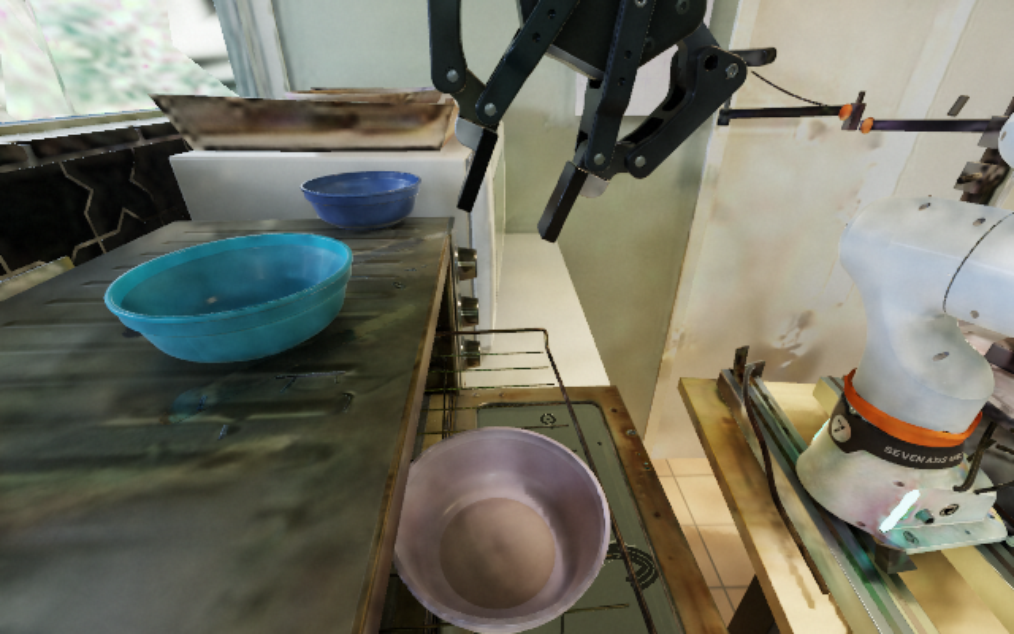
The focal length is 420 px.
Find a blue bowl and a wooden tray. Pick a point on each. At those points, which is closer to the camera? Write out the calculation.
Blue bowl: pixel (360, 197), depth: about 38.1 cm
Wooden tray: pixel (428, 127), depth: about 52.6 cm
Comparison: 38.1 < 52.6
Closer: blue bowl
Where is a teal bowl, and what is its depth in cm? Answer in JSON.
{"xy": [214, 284], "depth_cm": 26.9}
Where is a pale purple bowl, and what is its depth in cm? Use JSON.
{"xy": [463, 520], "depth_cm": 25.7}
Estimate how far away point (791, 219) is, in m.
1.20
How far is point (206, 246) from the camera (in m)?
0.27
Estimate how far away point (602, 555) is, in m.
0.20
